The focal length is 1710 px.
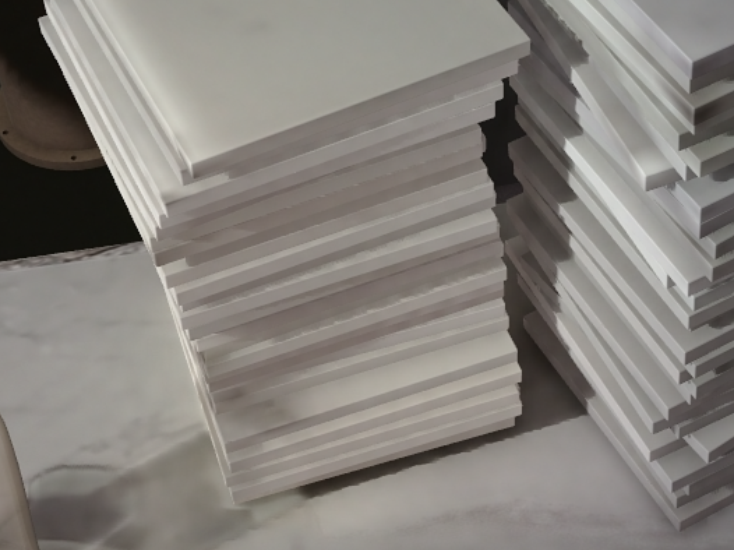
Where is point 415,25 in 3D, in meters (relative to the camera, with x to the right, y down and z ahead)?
(0.020, -0.104, 0.714)

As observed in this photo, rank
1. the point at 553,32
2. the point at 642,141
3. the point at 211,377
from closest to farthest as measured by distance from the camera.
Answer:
the point at 642,141 < the point at 553,32 < the point at 211,377

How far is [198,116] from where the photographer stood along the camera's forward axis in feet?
2.241

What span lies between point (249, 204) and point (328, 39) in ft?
0.249

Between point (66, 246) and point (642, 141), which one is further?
point (66, 246)

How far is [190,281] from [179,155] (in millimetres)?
75

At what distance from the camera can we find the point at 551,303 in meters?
0.876

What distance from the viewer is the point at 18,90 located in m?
1.765

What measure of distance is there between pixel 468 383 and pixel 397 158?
0.519ft

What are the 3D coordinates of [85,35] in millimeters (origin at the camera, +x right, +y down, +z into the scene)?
(-123, -104, 748)

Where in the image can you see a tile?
[450, 203]

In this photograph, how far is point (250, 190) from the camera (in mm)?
699

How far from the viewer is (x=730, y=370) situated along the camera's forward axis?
30.47 inches

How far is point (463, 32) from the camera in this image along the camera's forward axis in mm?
709

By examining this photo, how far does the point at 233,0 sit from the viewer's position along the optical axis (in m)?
0.730

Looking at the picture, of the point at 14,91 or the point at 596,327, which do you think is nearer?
the point at 596,327

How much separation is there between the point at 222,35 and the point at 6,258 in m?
1.063

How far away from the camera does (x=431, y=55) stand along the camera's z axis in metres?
0.701
